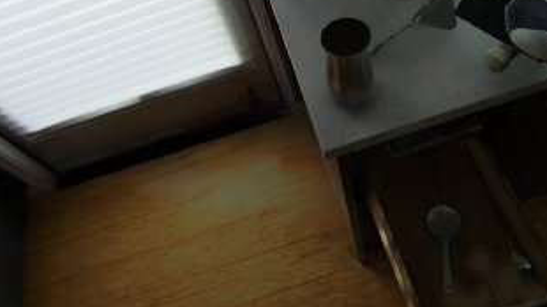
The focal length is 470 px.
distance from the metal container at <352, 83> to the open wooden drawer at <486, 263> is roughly 494 mm
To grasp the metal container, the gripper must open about 72 mm.
